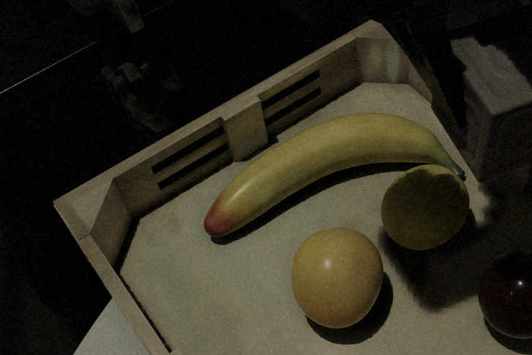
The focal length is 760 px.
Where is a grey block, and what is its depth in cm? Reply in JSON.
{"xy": [515, 94], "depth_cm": 33.0}
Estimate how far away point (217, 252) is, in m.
0.511
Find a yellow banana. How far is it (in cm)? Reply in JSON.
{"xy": [257, 194], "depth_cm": 50.5}
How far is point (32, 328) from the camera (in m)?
1.257
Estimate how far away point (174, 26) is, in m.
1.673
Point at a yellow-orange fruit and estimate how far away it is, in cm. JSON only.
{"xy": [338, 271], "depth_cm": 43.8}
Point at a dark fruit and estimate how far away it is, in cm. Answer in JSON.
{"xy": [508, 297], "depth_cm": 43.5}
